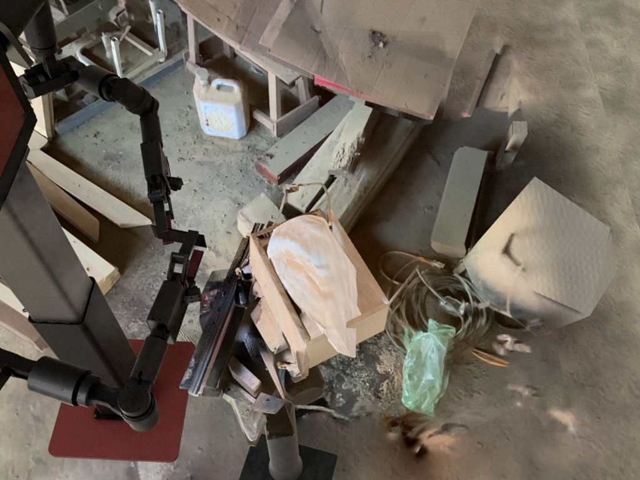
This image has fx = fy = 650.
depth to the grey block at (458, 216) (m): 2.9
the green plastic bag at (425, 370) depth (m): 2.5
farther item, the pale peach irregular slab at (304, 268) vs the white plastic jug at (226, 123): white plastic jug
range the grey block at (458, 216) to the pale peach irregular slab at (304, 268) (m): 1.8
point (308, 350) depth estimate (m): 1.2
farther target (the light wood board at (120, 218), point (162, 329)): light wood board at (120, 218)
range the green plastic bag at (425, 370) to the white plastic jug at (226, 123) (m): 1.5
